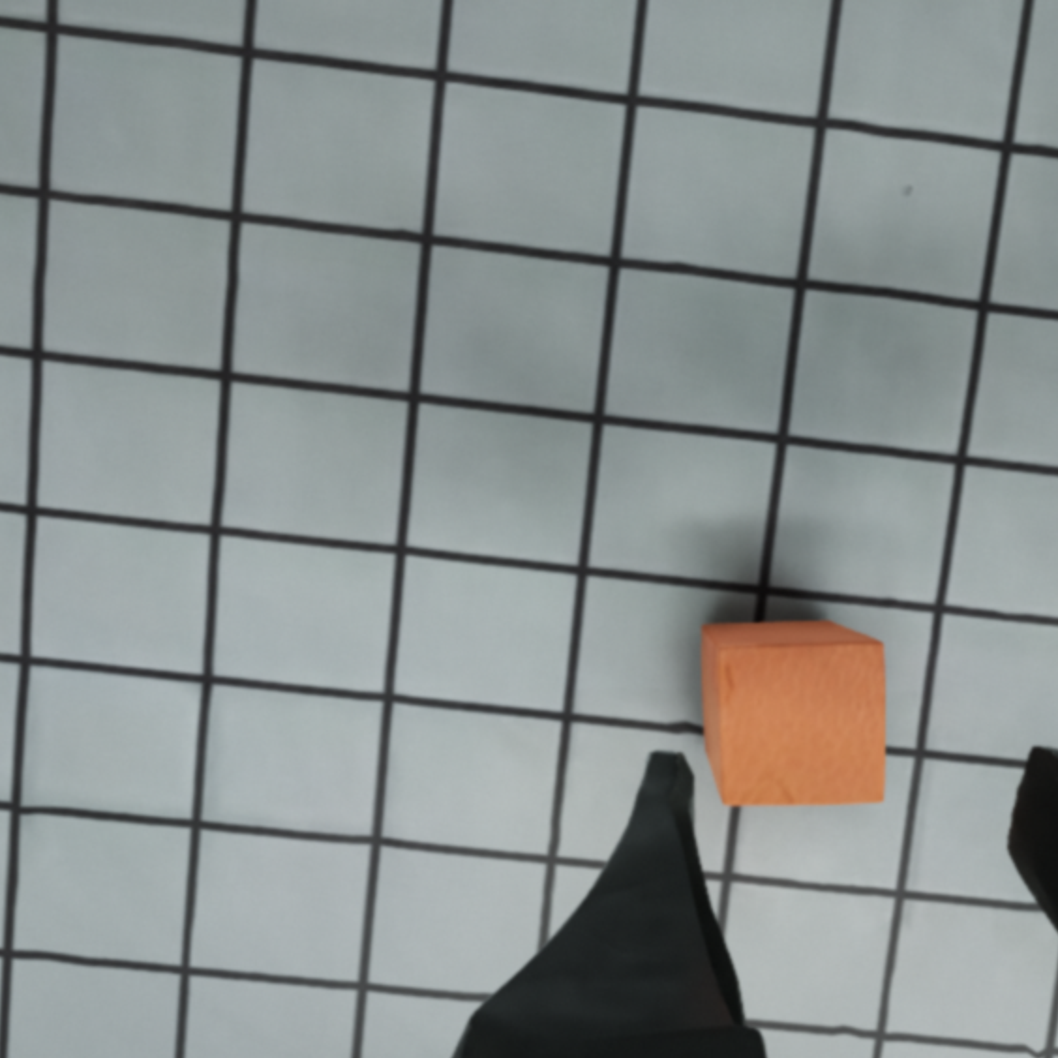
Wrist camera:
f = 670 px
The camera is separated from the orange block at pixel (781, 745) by 0.141 m.
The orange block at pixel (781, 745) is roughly 0.040 m across.
